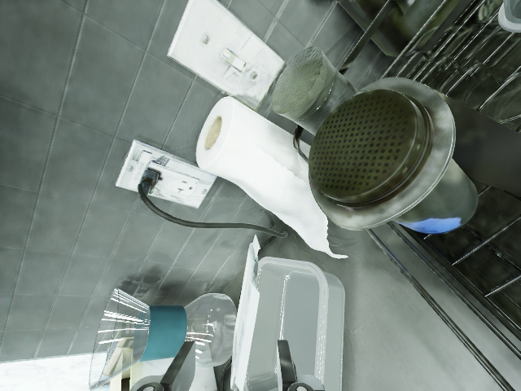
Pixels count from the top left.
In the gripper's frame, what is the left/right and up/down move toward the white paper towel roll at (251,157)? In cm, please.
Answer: right 0.5 cm, then up 14.3 cm
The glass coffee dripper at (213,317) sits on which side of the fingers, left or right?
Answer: left
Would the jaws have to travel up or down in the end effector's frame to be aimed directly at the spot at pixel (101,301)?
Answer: down
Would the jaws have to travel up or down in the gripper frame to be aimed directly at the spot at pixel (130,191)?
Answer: up
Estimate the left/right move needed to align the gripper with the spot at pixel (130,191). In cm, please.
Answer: left 15.5 cm
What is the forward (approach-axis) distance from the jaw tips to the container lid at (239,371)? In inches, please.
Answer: 5.9 in
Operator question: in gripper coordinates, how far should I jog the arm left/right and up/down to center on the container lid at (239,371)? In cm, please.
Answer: left 1.1 cm, then down 10.8 cm
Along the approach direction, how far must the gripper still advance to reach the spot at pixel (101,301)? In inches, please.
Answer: 10.4 in
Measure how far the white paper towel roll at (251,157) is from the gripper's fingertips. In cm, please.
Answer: 16.2 cm
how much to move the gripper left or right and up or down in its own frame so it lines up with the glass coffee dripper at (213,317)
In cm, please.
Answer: left 7.0 cm, then down 9.9 cm
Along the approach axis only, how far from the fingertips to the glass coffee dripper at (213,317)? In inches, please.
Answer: 11.0 in
